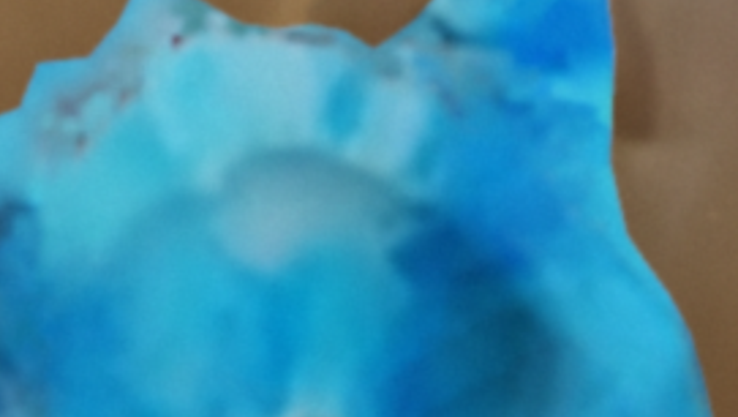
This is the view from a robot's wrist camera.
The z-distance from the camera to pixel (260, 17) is 0.160 m.
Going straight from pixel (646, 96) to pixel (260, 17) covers 0.035 m.
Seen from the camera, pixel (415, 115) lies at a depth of 0.141 m.
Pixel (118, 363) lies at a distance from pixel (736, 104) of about 0.059 m.
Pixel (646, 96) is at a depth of 0.160 m.
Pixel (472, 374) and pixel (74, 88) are 0.039 m apart.
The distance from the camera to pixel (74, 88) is 0.141 m.
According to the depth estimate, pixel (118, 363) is 0.145 m from the camera.
